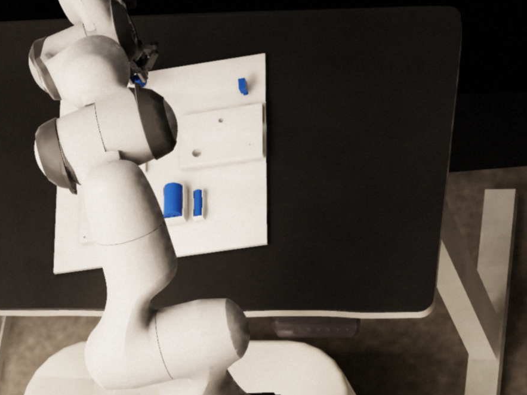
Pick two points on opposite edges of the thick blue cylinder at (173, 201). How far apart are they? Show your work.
True size ≈ 6.2 cm
Opposite edges: (173, 182), (173, 217)
Size in the image = 217 - 182 = 35 px
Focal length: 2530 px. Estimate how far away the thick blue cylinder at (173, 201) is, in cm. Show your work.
Depth = focal length * true size / size in the image = 2530 * 6.2 / 35 = 448.2 cm
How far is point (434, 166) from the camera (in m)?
4.265
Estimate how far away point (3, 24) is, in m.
4.694
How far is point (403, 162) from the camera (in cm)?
428.6
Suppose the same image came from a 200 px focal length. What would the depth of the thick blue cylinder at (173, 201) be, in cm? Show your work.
Depth = focal length * true size / size in the image = 200 * 6.2 / 35 = 35.4 cm
